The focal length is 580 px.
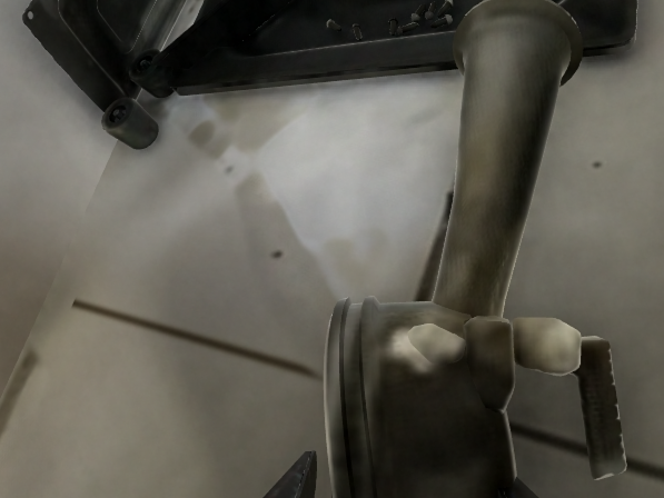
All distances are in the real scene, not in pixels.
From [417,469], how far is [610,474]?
0.04 meters

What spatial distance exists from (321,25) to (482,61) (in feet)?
0.49

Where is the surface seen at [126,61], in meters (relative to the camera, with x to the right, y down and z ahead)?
(-0.102, -0.094, 0.299)

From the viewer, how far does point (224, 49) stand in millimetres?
290

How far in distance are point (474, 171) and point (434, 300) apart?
33 mm

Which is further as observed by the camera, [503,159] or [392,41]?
[392,41]

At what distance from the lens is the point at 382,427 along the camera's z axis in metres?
0.10

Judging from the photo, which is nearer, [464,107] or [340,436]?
[340,436]

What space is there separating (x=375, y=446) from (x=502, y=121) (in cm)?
8.2

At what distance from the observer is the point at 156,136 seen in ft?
0.96

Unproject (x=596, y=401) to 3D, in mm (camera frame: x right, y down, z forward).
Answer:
(52, 30, 109)

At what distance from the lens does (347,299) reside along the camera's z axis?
12.7cm

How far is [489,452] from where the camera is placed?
0.322 ft

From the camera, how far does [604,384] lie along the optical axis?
0.11 meters

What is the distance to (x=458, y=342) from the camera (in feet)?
0.34

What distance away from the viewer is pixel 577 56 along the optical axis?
14.7cm

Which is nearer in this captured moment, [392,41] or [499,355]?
[499,355]
